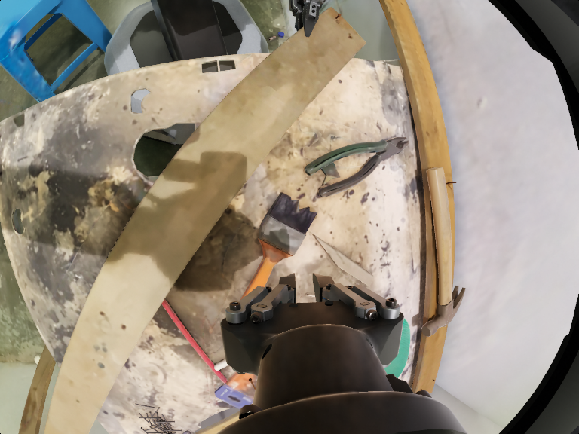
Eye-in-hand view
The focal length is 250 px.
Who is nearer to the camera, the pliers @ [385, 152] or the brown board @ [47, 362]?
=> pliers
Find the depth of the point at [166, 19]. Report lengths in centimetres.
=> 39.7
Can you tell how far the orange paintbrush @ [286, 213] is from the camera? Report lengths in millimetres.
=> 319
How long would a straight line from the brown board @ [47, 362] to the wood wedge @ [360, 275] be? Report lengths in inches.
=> 41.5
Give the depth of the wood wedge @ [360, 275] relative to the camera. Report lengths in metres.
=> 0.377
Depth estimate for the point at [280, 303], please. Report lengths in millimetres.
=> 141
